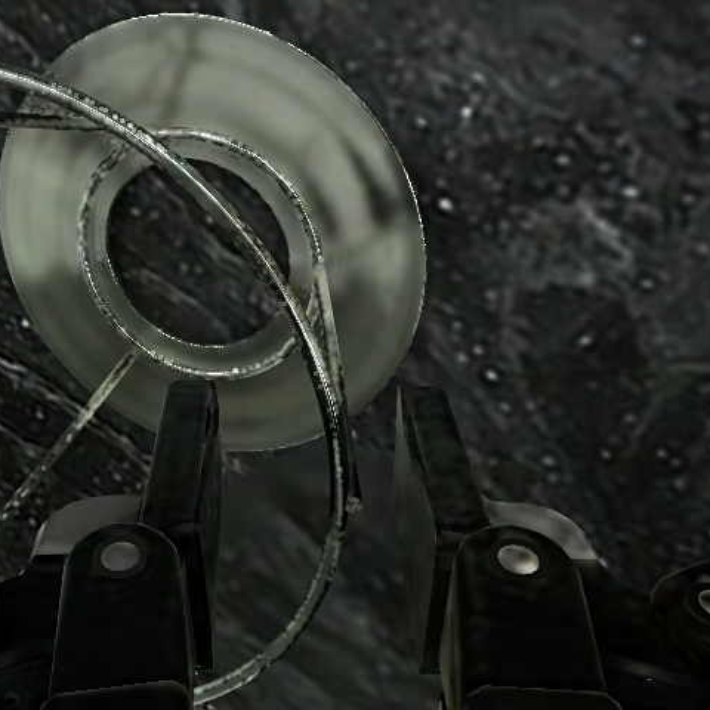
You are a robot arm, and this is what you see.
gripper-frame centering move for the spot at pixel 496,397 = right by 4.2 cm and down by 2.2 cm
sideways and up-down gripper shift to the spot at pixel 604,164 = right by 5.5 cm and up by 2.9 cm
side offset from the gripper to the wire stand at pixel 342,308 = right by 1.0 cm
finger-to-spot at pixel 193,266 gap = 7.8 cm
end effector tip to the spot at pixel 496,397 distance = 7.1 cm
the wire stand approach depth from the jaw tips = 6.2 cm
